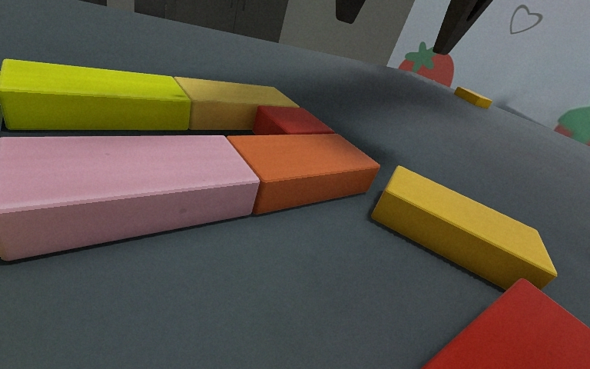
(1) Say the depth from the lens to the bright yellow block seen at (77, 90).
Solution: approx. 105mm
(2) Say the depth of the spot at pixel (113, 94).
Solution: approx. 110mm
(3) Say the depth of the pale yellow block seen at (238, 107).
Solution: approx. 143mm
